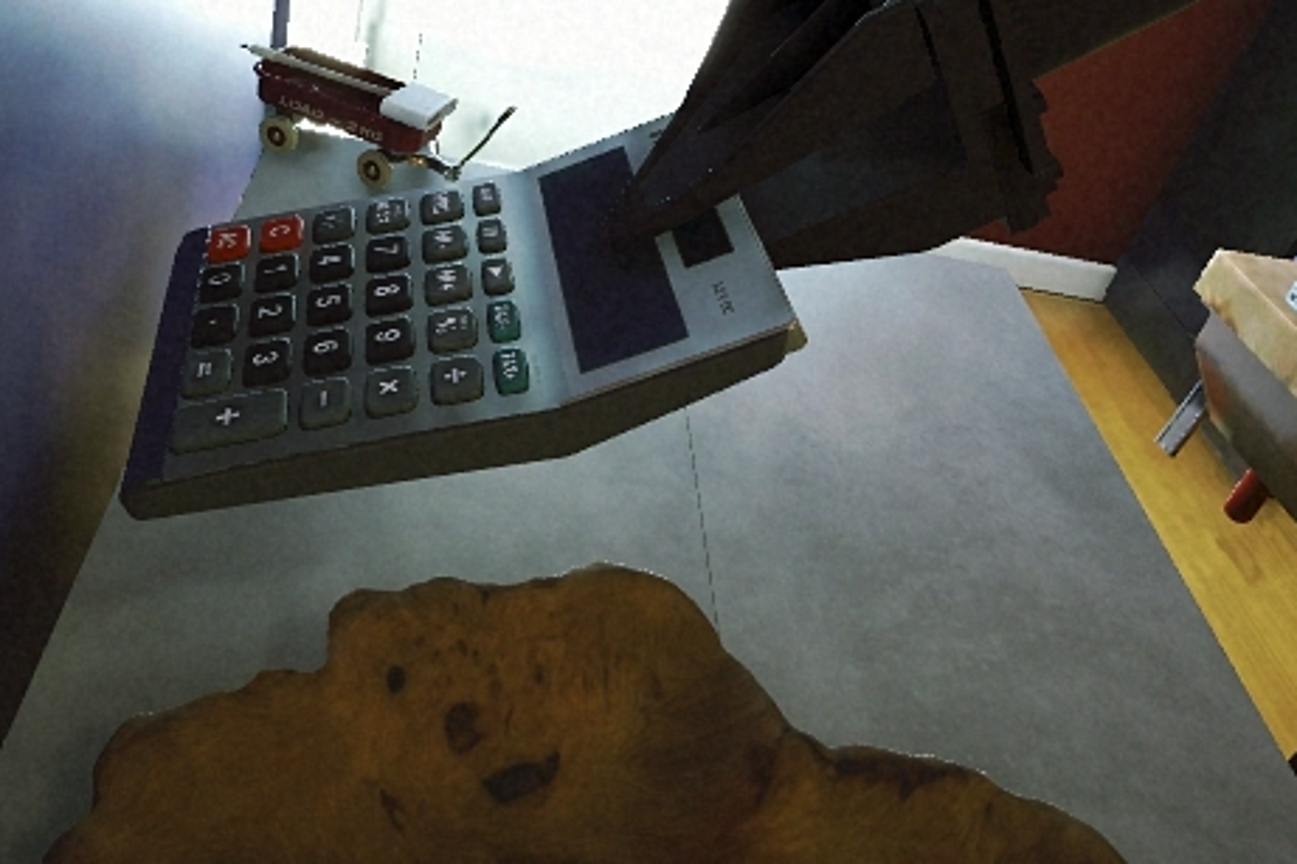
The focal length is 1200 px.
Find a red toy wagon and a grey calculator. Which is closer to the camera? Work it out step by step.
Red toy wagon: at (336, 105), depth ≈ 61.5 cm
Grey calculator: at (358, 327), depth ≈ 27.3 cm
Compare the depths: 27.3 < 61.5
Answer: grey calculator
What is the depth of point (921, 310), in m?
0.667
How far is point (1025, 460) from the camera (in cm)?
57.3
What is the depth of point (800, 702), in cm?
42.1
